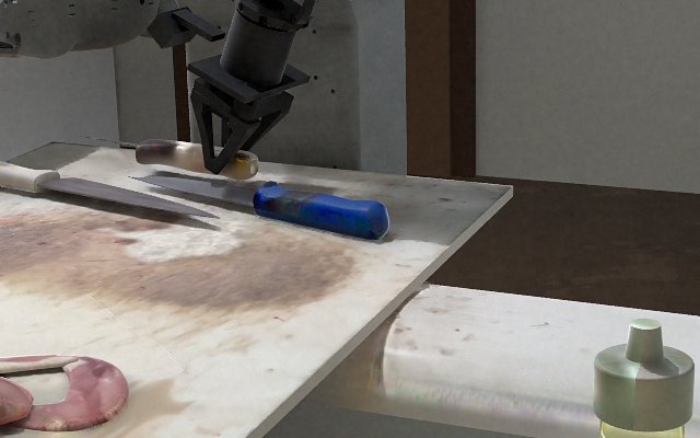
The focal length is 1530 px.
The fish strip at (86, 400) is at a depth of 93 centimetres.
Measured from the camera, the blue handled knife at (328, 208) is 127 centimetres away.
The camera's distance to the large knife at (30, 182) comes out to 138 centimetres.
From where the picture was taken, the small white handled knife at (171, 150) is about 142 centimetres away.
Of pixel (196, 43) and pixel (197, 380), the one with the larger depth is pixel (196, 43).
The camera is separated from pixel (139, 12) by 164 centimetres.
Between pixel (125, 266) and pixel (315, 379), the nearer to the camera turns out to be pixel (315, 379).
